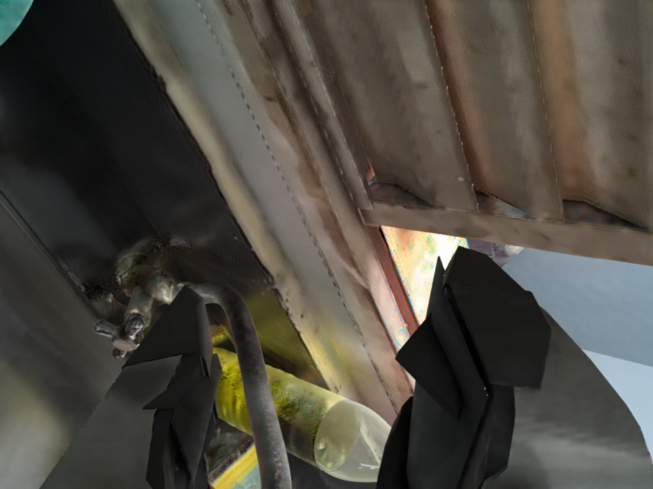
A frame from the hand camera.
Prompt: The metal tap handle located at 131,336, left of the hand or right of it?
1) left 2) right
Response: 1)

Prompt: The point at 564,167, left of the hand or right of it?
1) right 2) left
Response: 1)

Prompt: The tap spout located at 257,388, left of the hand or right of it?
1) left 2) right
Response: 1)

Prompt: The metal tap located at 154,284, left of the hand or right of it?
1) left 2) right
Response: 1)

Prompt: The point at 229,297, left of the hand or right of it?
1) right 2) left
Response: 2)

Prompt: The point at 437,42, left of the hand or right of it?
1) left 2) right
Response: 2)

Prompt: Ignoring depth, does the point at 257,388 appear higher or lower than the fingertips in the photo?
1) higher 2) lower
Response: 2)

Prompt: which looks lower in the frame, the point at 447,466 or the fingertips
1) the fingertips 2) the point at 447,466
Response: 2)

